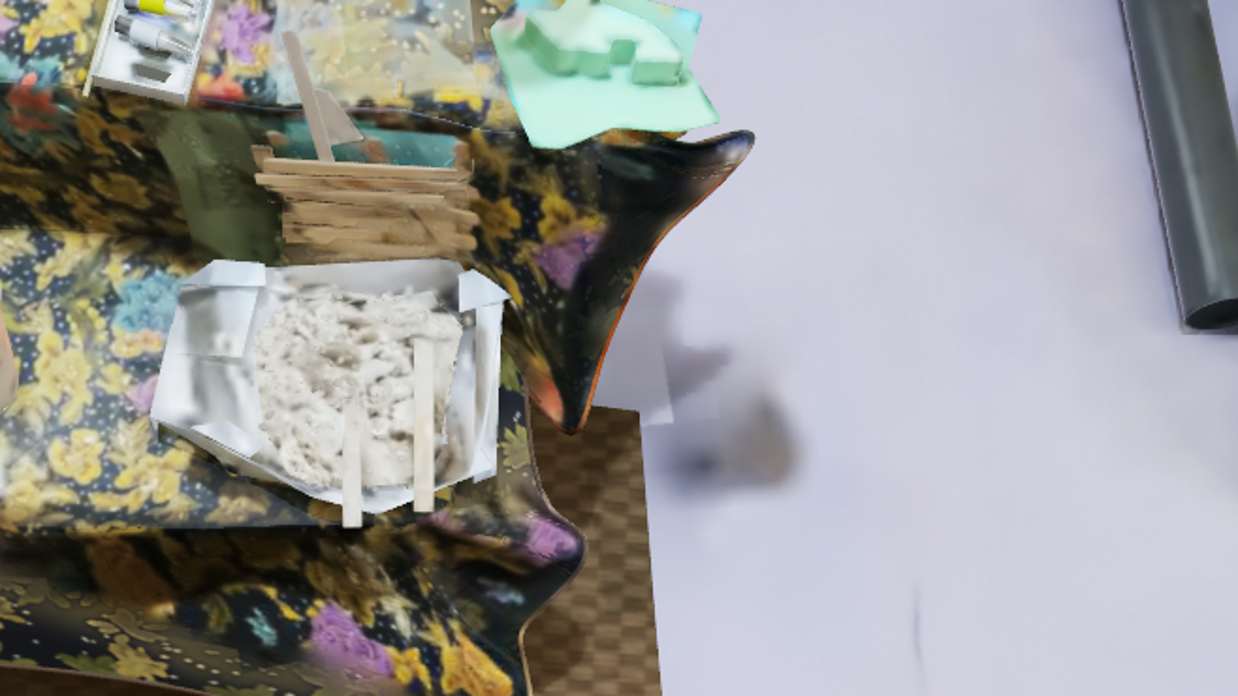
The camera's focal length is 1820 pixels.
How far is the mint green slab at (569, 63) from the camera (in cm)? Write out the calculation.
True span ~ 10.2 cm
Endpoints: (502, 73), (694, 46)
Span in the image = sqrt((694 - 502)**2 + (73 - 46)**2) = 194 px
Depth = focal length * true span / span in the image = 1820 * 10.2 / 194 = 95.7 cm
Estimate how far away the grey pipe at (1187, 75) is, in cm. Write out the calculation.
True span ~ 5.7 cm
Endpoints: (1138, 86), (1221, 69)
Span in the image = sqrt((1221 - 1138)**2 + (86 - 69)**2) = 85 px
Depth = focal length * true span / span in the image = 1820 * 5.7 / 85 = 122.0 cm
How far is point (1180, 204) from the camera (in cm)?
125.0
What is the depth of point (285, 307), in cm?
100.2
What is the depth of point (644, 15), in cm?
94.9
